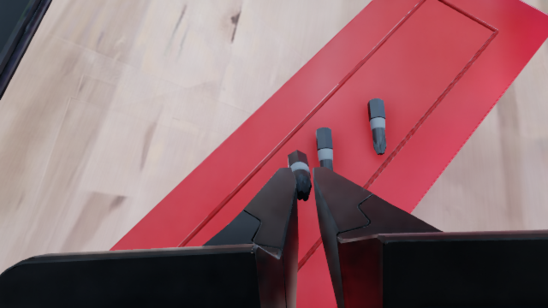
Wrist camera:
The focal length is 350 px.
The surface at (167, 213) to the surface at (72, 119), how far, in cm? Tell me briefly.
Roughly 19.1 cm.
Are the camera and the surface at (501, 93) less than 8 cm apart? True or false?
False.
Please report the distance between the lens and the surface at (472, 62). In cm, please. Answer in a sentence.
I'd say 16.5 cm.
Which of the surface at (171, 127) and the surface at (167, 213) is the camera farther from? Answer in a sentence.
It's the surface at (171, 127).
How far does the camera sit from the surface at (507, 19), in cm? Answer in a sentence.
I'd say 17.5 cm.
